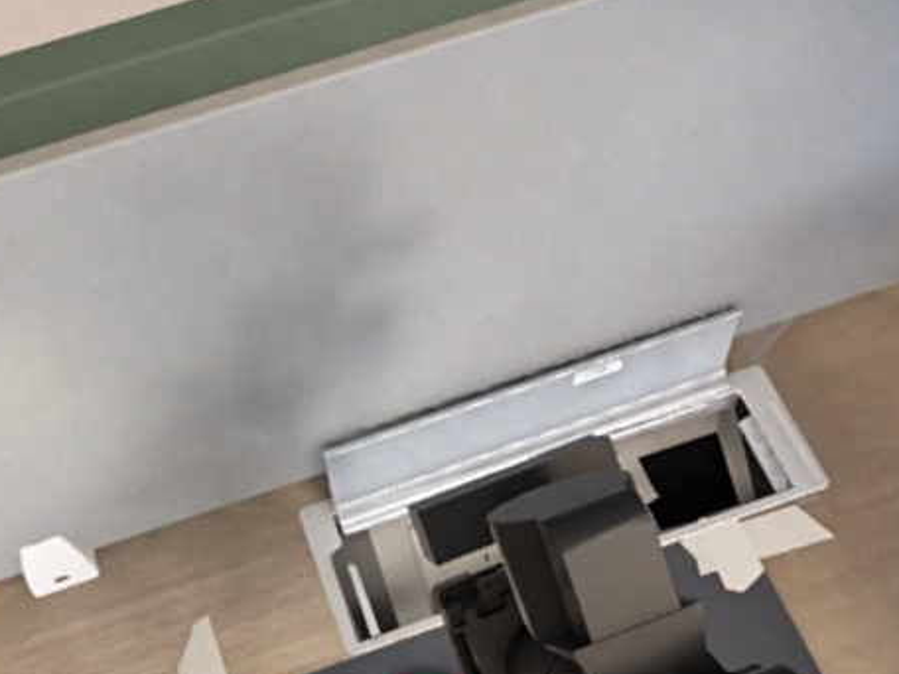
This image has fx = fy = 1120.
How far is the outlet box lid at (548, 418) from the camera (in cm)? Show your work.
Real size ~ 30.6 cm
Endpoints: (331, 494), (727, 356)
Size in the image = sqrt((727 - 331)**2 + (494 - 356)**2) = 419 px
Depth = focal length * real size / size in the image = 1120 * 30.6 / 419 = 81.8 cm
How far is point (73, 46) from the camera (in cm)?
44.0
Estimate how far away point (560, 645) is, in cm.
40.1
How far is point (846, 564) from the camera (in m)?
0.765
